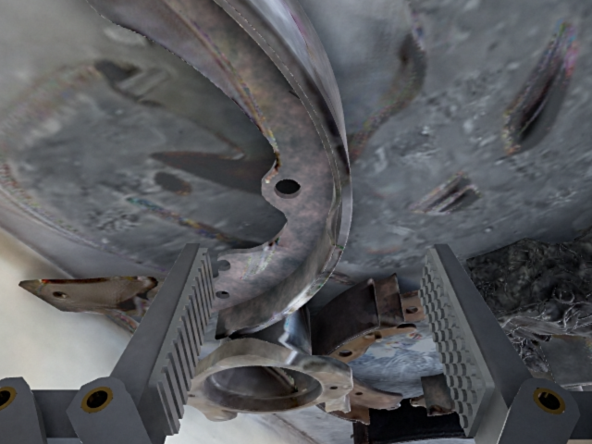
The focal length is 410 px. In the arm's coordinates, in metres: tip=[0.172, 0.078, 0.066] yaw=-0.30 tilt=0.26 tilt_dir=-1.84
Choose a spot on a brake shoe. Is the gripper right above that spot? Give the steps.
Brake shoe: pixel (218, 8)
Spot straight below the gripper: (314, 195)
Offset right in the image: about -0.028 m
Offset up in the image: about 0.074 m
Image right, in the arm's axes = (cos(yaw), sin(yaw)) = (cos(-0.30), sin(-0.30)) = (0.955, -0.296)
Image up, in the arm's axes = (-sin(yaw), cos(yaw)) = (0.296, 0.955)
Move = offset right * image right + offset up * image up = -0.028 * (0.955, -0.296) + 0.074 * (0.296, 0.955) = (-0.005, 0.079) m
Goal = tip + move = (0.172, 0.078) + (-0.005, 0.079) = (0.167, 0.157) m
Distance to move = sqrt((-0.005)^2 + 0.079^2) = 0.079 m
Lined up (within 0.02 m)? 0.079 >= 0.02, so no
